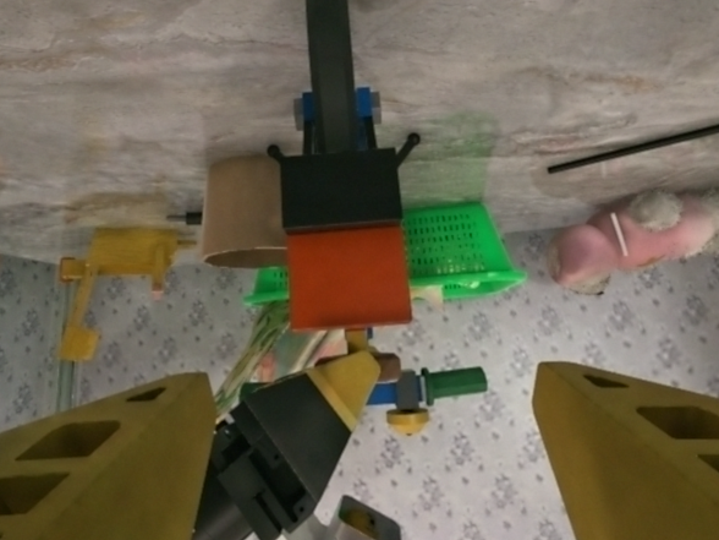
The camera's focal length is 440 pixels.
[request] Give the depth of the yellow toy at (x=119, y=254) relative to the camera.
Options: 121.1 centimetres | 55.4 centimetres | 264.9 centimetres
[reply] 55.4 centimetres
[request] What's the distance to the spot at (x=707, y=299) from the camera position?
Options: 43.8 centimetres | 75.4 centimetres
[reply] 75.4 centimetres
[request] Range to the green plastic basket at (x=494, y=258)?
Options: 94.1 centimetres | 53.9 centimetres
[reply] 53.9 centimetres
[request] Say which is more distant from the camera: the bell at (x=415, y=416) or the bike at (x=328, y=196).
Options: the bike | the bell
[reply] the bell
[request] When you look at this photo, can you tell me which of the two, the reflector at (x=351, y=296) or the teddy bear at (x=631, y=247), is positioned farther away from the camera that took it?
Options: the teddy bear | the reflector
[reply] the teddy bear
